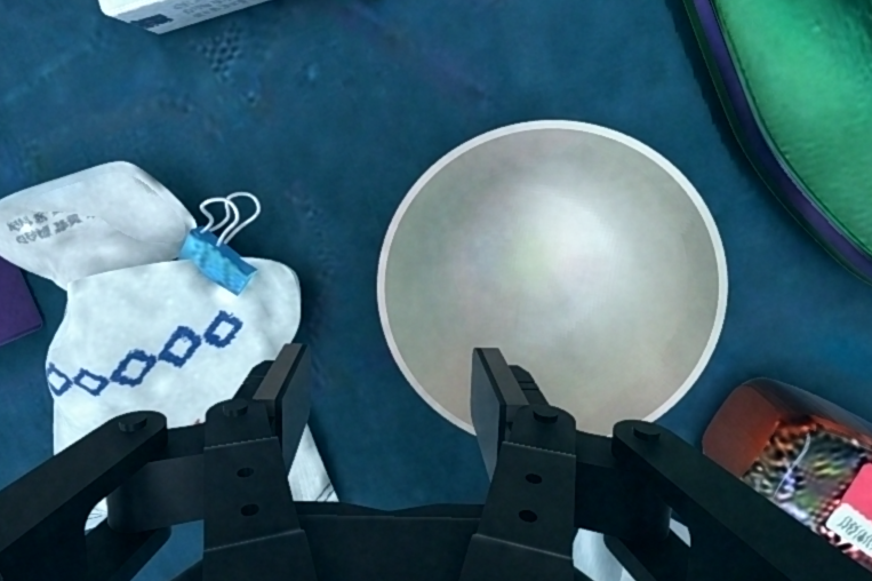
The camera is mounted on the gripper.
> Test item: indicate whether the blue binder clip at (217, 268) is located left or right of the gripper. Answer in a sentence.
To reach the blue binder clip at (217, 268), the hand has to go left.
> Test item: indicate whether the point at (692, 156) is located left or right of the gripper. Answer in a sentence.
To reach the point at (692, 156), the hand has to go right.
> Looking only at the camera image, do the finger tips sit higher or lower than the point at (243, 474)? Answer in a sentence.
In the camera image, the finger tips appear higher than the point at (243, 474).
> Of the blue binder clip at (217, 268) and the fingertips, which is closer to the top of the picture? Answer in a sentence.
The blue binder clip at (217, 268) is nearer the top of the picture than the fingertips.
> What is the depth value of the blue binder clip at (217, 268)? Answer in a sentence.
The blue binder clip at (217, 268) sits 22.6 cm from the camera.
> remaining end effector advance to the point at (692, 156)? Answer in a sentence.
Moving straight along its axis, the tool tip reaches the level of the point at (692, 156) after 9.2 cm.
